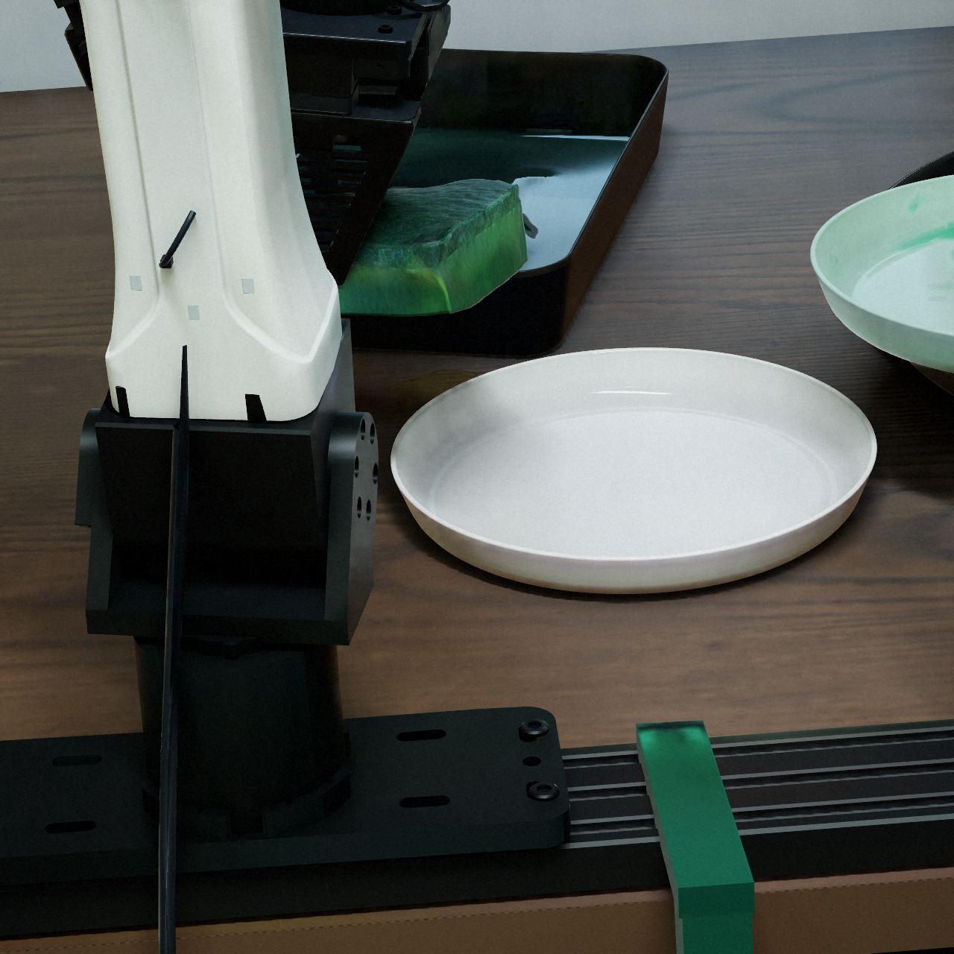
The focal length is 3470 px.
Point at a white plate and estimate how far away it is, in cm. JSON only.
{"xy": [752, 490], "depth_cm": 132.4}
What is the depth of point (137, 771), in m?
1.10
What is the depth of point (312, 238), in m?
1.03
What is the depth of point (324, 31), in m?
1.18
